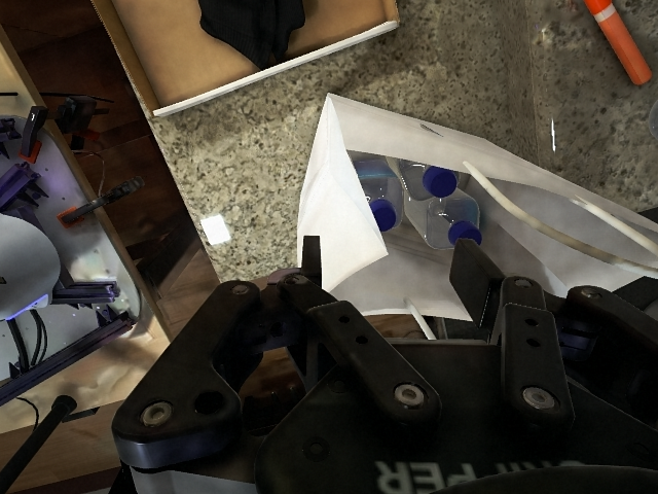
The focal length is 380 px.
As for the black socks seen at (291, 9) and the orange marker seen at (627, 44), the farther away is the black socks.
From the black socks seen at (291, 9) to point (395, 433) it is 48.6 cm.
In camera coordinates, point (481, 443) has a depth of 7.3 cm.
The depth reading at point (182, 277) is 154.6 cm.
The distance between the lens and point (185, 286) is 156.2 cm.
